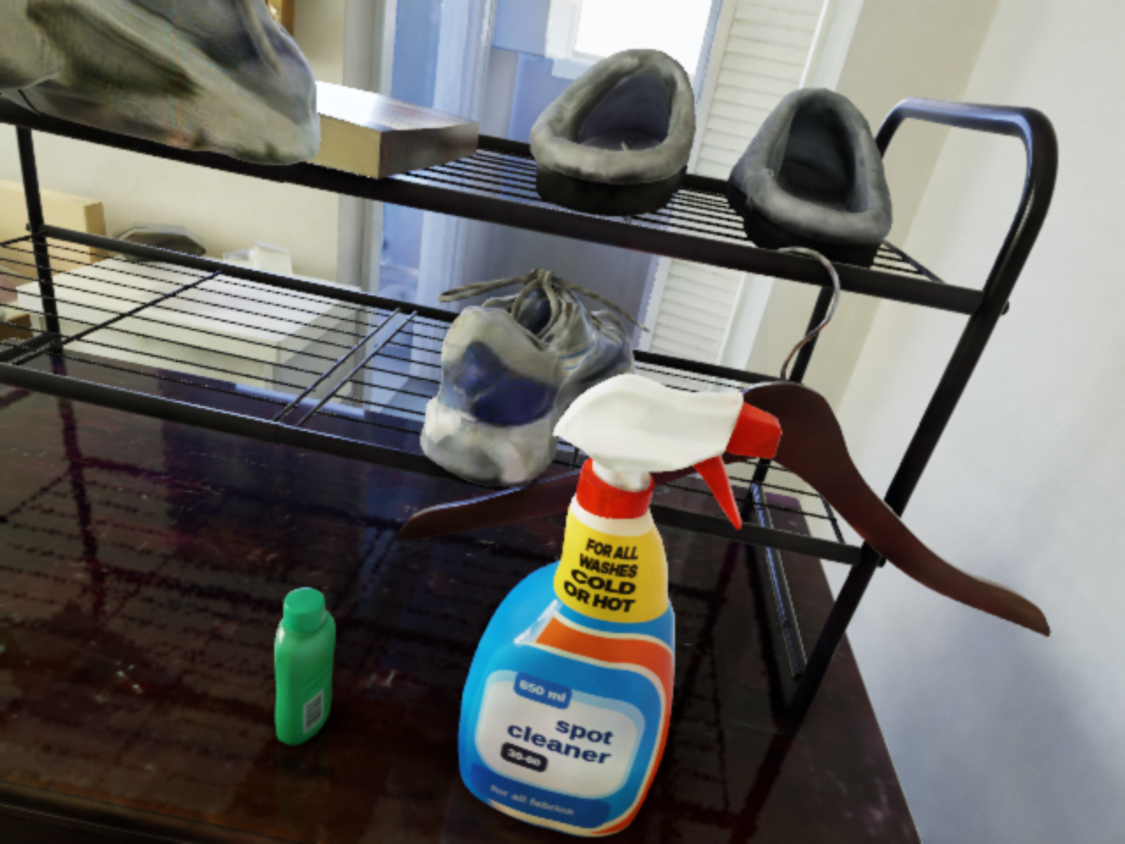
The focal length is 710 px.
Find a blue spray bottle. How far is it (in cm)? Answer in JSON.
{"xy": [537, 739], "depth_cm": 37.4}
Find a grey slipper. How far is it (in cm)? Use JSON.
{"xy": [603, 123], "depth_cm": 58.2}
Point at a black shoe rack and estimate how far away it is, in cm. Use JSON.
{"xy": [524, 217], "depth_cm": 39.0}
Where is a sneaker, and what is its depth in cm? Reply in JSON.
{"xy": [500, 419], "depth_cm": 43.5}
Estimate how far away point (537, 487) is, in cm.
45.1
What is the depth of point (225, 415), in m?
0.47
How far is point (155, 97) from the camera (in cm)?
21.6
